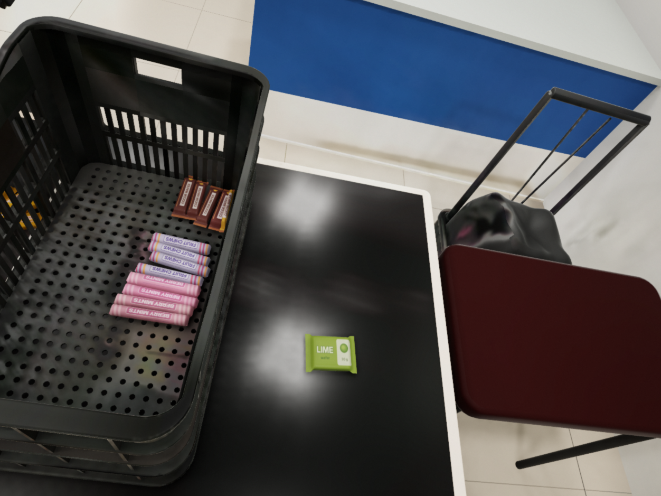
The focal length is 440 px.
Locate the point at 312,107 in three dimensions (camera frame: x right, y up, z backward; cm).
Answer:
(-8.6, 66.1, -206.5)

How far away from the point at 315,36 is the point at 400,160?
2.574ft

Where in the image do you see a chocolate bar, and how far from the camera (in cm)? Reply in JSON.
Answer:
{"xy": [198, 189], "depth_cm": 91.8}

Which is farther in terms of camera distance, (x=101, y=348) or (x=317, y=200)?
(x=317, y=200)

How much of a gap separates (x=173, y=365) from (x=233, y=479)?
203 millimetres

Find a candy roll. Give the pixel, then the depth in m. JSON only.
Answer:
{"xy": [199, 269], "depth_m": 0.816}

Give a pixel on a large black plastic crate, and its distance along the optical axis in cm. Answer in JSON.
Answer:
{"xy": [68, 95], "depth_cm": 77.1}

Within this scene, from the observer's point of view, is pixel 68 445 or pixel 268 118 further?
pixel 268 118

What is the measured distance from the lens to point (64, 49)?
703 millimetres

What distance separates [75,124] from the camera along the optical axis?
82.2 centimetres

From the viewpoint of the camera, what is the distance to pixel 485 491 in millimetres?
1543

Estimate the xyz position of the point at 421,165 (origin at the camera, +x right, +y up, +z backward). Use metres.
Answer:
(0.477, 0.437, -2.319)

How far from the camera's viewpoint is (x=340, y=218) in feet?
3.304

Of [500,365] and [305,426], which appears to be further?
[500,365]

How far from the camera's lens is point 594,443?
1.295 metres

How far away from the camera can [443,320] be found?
92.2 centimetres

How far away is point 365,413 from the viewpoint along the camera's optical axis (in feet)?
2.553

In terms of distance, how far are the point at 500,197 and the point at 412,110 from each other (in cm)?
76.4

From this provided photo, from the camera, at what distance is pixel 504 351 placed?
0.998 meters

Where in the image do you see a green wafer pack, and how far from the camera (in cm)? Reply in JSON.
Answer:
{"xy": [316, 357], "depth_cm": 79.4}

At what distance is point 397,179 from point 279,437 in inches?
69.39
